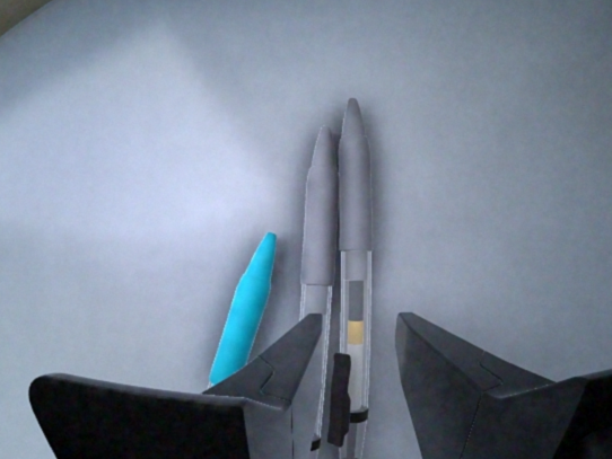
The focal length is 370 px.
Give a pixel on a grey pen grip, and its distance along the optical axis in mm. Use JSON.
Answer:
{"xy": [352, 217], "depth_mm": 124}

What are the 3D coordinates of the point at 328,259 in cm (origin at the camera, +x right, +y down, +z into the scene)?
(0.7, 1.0, 12.3)

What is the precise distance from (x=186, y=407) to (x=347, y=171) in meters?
0.105

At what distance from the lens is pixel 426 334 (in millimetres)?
82

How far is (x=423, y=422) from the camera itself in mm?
75

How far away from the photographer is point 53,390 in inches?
1.28

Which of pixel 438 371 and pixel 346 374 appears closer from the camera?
pixel 438 371

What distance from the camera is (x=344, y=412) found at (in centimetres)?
11.3

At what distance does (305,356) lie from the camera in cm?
7.1

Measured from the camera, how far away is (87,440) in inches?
1.35

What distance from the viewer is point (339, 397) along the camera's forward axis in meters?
0.114

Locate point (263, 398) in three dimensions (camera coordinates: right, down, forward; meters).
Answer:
(-0.007, 0.026, 0.054)

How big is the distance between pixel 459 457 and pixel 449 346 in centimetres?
2.4

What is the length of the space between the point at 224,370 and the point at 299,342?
54mm

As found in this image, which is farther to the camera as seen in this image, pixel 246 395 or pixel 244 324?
pixel 244 324

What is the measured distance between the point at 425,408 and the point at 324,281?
5.7cm

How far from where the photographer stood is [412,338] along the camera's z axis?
8.5cm

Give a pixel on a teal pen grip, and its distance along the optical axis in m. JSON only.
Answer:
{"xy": [243, 312], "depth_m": 0.122}

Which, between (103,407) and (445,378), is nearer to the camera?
(103,407)
